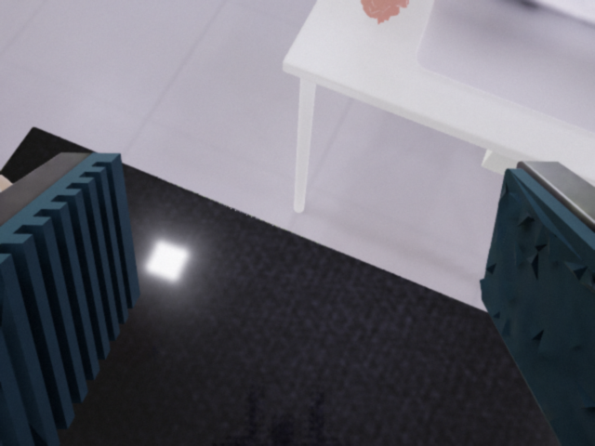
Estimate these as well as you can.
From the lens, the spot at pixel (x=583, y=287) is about 2.0 inches away.
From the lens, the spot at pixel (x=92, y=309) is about 2.6 inches away.
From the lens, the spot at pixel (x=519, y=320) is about 2.6 inches away.
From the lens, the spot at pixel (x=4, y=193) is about 2.4 inches away.
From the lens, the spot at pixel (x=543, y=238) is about 2.4 inches away.
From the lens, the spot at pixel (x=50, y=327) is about 2.1 inches away.
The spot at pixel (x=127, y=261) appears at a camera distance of 3.1 inches.
